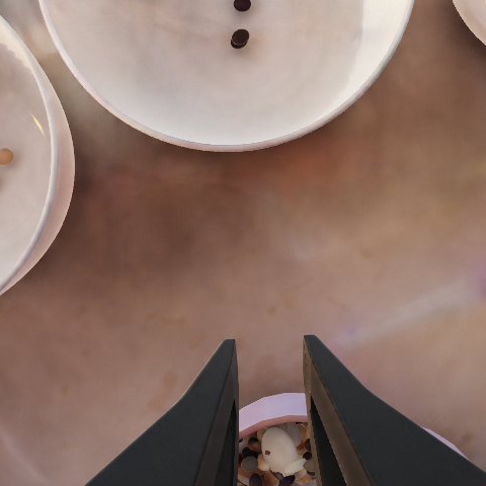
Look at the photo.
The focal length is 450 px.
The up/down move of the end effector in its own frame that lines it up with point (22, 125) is 3.6 centimetres up.
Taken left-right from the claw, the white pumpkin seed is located 0.6 centimetres right.
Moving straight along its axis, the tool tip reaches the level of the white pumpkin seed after 3.0 centimetres.
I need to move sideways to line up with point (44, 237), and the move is 7.1 centimetres left.
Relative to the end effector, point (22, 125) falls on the left.
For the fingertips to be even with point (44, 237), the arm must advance 4.1 centimetres.
